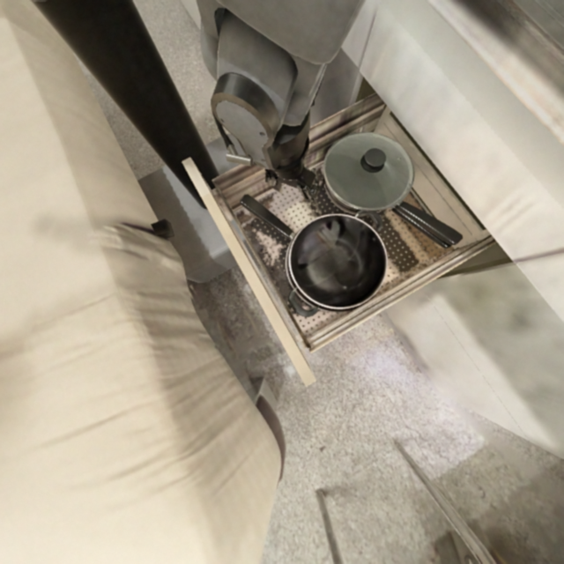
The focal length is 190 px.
Q: distance between the surface at (1, 382) and the black pan at (322, 256)?
Options: 0.67 m | 0.37 m
Answer: 0.67 m
i need the depth for the black pan at (322, 256)
Options: 0.51 m | 0.06 m | 0.24 m | 0.12 m
Answer: 0.51 m
is the surface at (278, 471) behind the surface at (156, 325) depth-wise
Options: No | Yes
Answer: Yes
Distance of the glass pot lid at (363, 159) from the lens?
Options: 0.46 m | 0.24 m
Answer: 0.46 m
What's the camera's distance to the surface at (161, 212)?
Options: 0.78 m | 0.51 m
Answer: 0.78 m
Please report the distance between the lens and the surface at (160, 299).
Options: 0.92 m | 0.42 m
Answer: 0.42 m
How far into the scene is the surface at (73, 339), counting from the camera?
Options: 0.16 m | 0.34 m
Answer: 0.34 m
